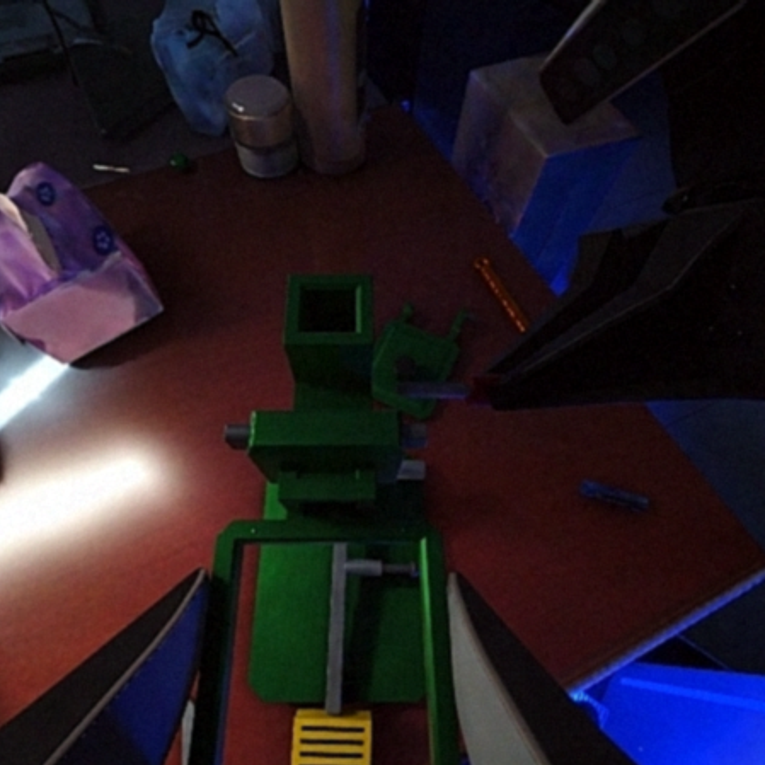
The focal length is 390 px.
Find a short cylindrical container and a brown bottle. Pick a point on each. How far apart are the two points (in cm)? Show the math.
Short cylindrical container: pixel (256, 101), depth: about 35.3 cm
Brown bottle: pixel (324, 67), depth: about 32.9 cm
Difference across the image: about 6.5 cm
Depth difference = 35.3 - 32.9 = 2.4 cm
Distance = sqrt(difference across the image^2 + depth difference^2) = sqrt(6.5^2 + 2.4^2) = 6.9 cm
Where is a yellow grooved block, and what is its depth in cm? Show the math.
Location: (329, 738)
Edge pixels: (293, 743), (371, 743)
Size in pixels = 371 - 293 = 78 px
True size: about 4.2 cm
Distance from the camera = focal length * true size / size in pixels = 390 * 4.2 / 78 = 21.0 cm
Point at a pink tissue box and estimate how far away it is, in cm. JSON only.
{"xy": [69, 304], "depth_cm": 28.8}
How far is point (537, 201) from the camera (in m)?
0.44
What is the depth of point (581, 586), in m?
0.27
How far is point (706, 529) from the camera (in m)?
0.28
